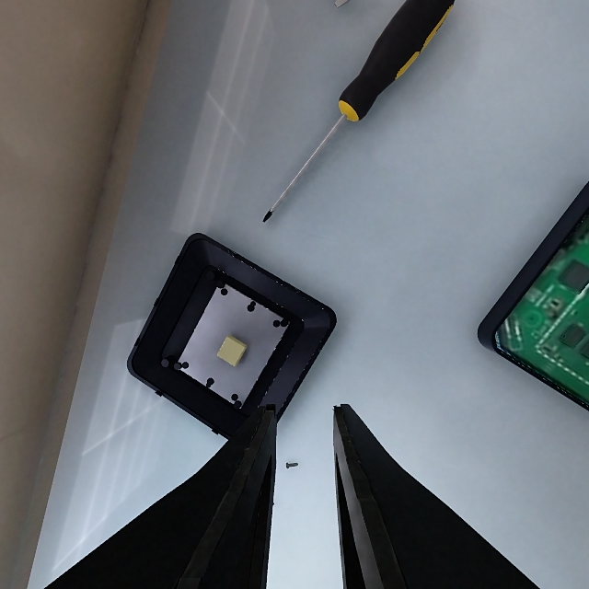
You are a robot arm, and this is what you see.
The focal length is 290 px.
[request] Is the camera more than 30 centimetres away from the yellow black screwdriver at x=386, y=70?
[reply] No.
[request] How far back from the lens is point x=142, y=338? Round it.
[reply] About 19 centimetres.
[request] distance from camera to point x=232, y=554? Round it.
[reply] About 4 centimetres.
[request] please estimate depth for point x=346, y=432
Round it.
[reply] About 7 centimetres.
